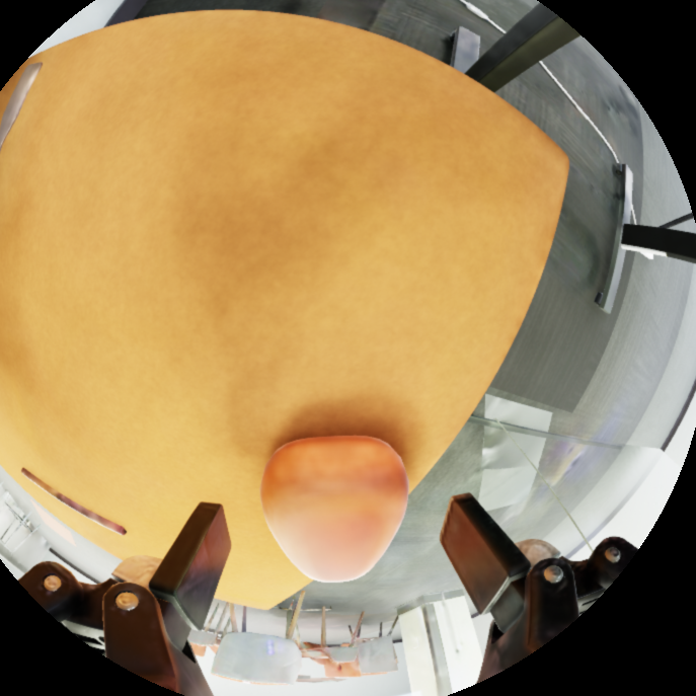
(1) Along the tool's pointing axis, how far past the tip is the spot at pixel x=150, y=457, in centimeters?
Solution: 1.1
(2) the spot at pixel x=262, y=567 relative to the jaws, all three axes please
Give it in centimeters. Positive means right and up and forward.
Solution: [-3.9, -8.5, +3.7]
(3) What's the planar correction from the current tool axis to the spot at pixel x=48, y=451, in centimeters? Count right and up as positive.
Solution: [-17.3, -1.6]
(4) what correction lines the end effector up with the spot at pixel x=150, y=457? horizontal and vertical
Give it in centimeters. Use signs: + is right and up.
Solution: [-7.4, +1.0]
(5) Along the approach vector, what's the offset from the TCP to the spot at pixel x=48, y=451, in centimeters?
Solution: 1.9
